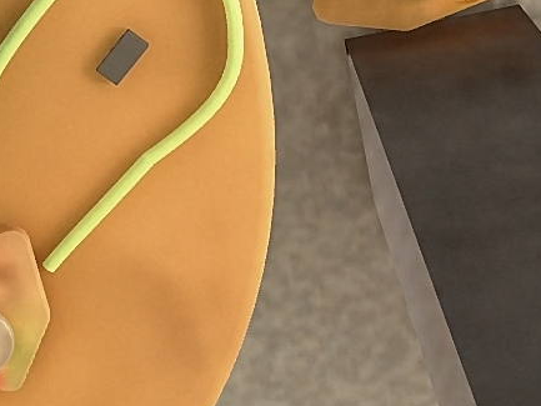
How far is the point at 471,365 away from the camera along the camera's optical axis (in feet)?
2.180

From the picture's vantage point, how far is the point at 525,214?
79.5 centimetres

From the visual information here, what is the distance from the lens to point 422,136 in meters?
0.926

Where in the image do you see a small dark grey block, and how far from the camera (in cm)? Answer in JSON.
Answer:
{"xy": [111, 69], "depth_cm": 33.1}

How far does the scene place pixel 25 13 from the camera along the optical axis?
0.325 m

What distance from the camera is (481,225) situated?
794 millimetres

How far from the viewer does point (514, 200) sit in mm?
814

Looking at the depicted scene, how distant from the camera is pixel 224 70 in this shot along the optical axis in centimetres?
33.3

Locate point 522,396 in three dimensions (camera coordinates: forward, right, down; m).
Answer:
(0.633, 0.109, 0.084)

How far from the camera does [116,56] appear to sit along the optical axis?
330 millimetres
